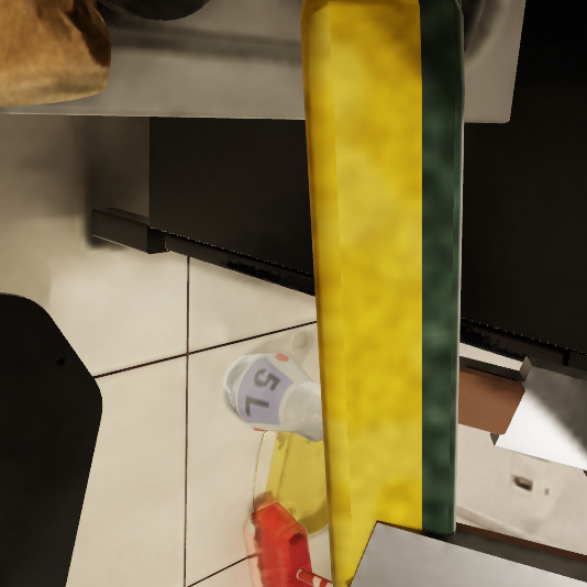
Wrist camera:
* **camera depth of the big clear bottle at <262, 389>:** 142.2 centimeters
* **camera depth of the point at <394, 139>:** 10.8 centimeters
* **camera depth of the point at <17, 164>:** 113.7 centimeters
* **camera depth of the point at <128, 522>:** 144.6 centimeters
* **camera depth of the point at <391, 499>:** 13.1 centimeters
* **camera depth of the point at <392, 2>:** 10.4 centimeters
